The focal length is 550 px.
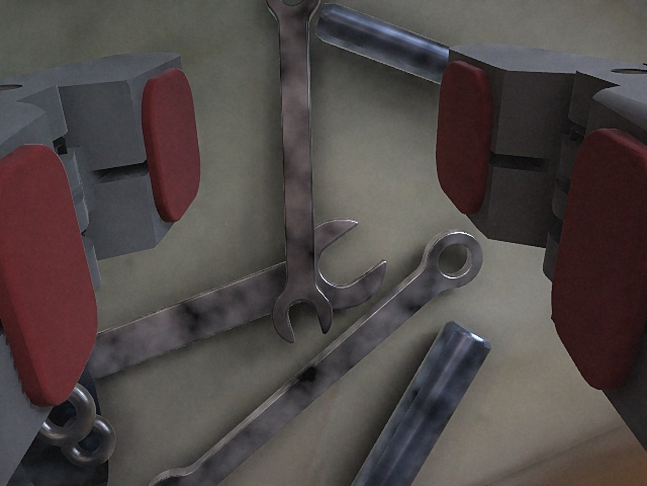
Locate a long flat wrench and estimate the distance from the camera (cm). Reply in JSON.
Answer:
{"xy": [118, 338], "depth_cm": 19.2}

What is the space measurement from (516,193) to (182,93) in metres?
0.08

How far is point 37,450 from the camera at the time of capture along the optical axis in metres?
0.20

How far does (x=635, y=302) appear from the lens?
0.06m

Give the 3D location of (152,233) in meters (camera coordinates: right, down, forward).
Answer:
(-0.035, -0.002, 0.113)

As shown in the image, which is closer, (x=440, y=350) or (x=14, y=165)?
(x=14, y=165)

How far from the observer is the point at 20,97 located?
0.258 feet

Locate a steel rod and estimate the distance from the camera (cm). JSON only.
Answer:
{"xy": [338, 30], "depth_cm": 17.0}

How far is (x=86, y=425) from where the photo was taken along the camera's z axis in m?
0.18

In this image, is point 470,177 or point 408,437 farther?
point 408,437

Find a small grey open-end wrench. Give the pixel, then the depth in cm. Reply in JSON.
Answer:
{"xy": [300, 81], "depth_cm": 18.1}

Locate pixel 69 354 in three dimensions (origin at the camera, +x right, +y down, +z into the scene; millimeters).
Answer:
(-33, 14, 71)

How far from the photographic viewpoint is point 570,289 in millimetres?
76

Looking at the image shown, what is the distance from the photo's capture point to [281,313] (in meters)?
0.19

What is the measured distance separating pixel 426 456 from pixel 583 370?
12.7 cm

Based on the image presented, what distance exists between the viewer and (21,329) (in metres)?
0.06

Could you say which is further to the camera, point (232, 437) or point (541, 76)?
point (232, 437)

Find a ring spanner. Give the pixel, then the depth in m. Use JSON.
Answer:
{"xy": [414, 292], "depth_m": 0.188}

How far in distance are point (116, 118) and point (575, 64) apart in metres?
0.09

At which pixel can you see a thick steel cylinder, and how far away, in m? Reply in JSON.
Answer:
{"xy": [440, 366], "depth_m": 0.182}

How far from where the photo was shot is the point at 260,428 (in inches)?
7.60
